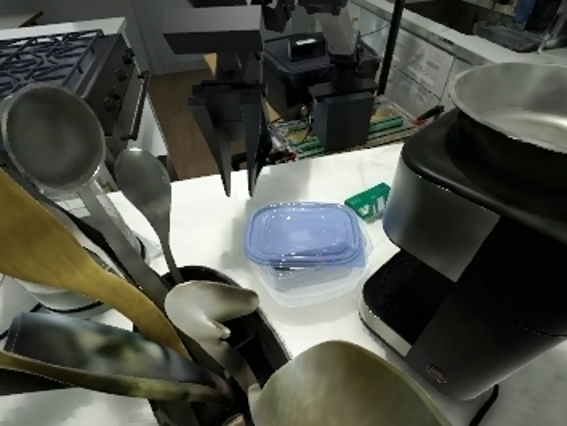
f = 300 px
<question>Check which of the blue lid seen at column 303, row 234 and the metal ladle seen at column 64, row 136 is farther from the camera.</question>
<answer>blue lid</answer>
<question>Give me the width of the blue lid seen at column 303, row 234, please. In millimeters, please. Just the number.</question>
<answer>157</answer>
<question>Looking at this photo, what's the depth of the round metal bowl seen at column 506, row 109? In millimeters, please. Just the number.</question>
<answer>243</answer>
